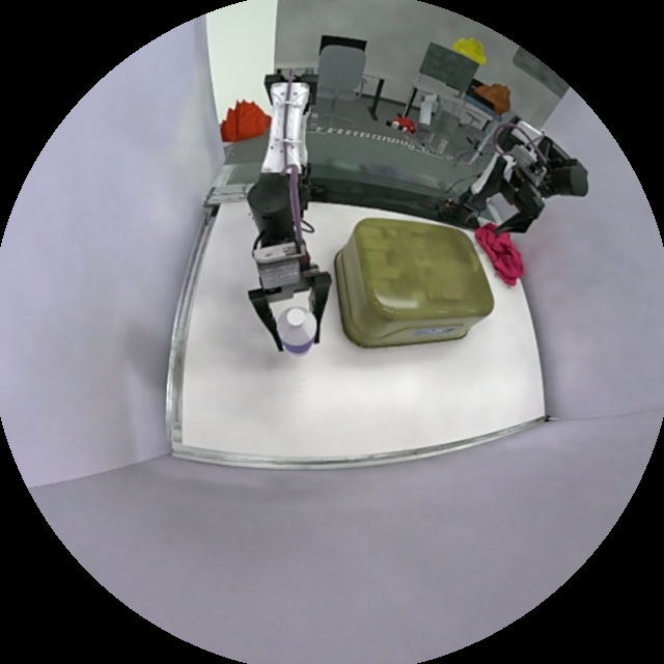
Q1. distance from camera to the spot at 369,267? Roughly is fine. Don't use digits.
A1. Forty-three centimetres

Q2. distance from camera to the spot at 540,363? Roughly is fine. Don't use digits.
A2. Sixty-two centimetres

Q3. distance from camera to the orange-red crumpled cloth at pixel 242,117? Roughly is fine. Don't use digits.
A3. Sixty-seven centimetres

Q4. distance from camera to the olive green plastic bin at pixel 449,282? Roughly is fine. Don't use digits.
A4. Forty-five centimetres

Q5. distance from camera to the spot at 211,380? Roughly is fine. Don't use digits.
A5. Forty-eight centimetres

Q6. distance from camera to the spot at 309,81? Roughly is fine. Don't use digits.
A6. Twenty-three centimetres

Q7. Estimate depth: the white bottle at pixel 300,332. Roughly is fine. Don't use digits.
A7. Twenty-eight centimetres

